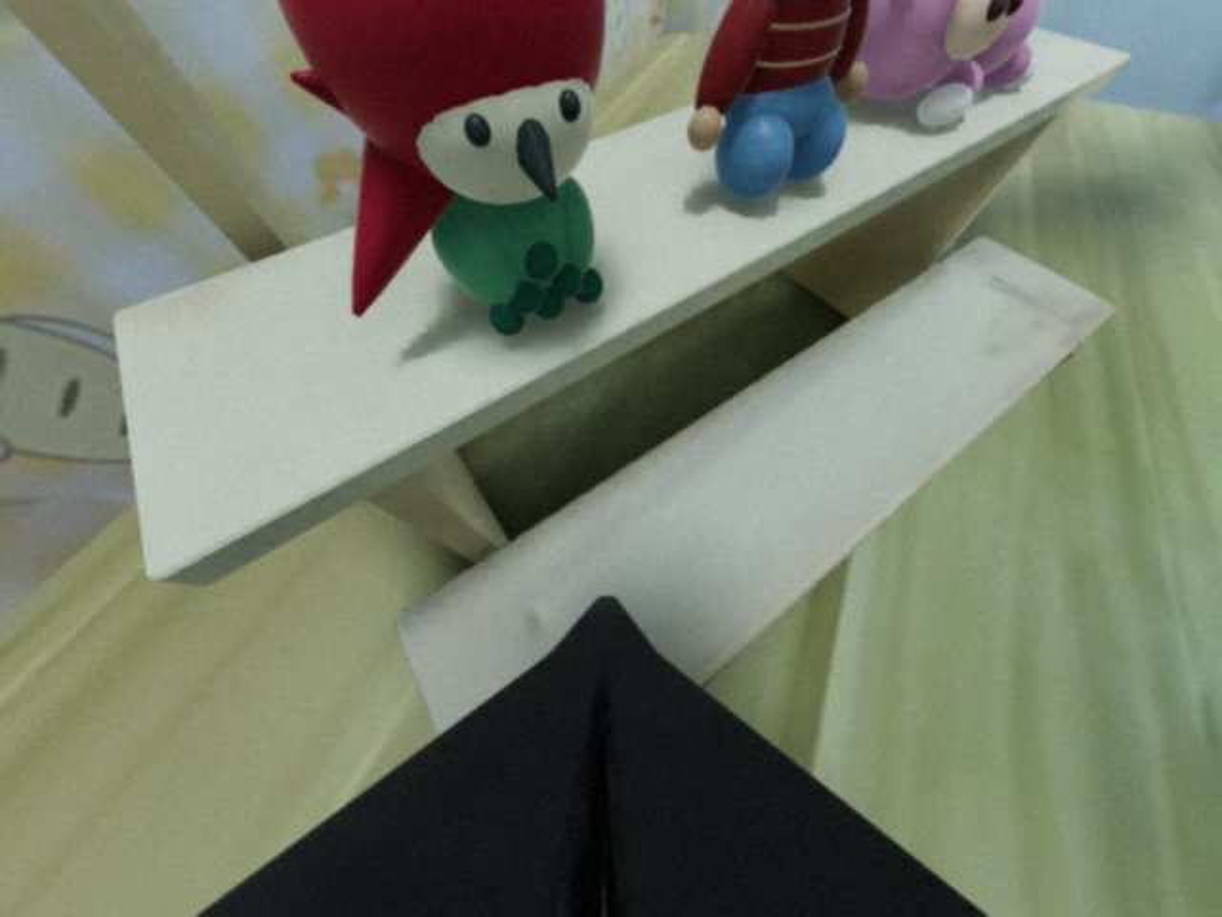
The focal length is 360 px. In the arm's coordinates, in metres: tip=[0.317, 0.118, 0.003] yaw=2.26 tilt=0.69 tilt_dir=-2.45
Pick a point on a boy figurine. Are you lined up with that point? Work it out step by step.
Boy figurine: at (762, 102)
Going straight down, the gripper lands at: (607, 624)
Offset right in the picture ≈ 0.031 m
Offset up in the picture ≈ 0.091 m
Picture right, in the arm's axes = (cos(yaw), sin(yaw)) = (cos(2.26), sin(2.26)) = (-0.636, 0.772)
Picture up, in the arm's axes = (-sin(yaw), cos(yaw)) = (-0.772, -0.636)
Move = offset right × picture right + offset up × picture up = 0.031 × (-0.636, 0.772) + 0.091 × (-0.772, -0.636) = (-0.090, -0.034) m
Target = tip + move = (0.317, 0.118) + (-0.090, -0.034) = (0.227, 0.084) m
Distance to move = √((-0.090)² + (-0.034)²) = 0.096 m
Lined up (within 0.02 m)? 0.096 ≥ 0.02, so no
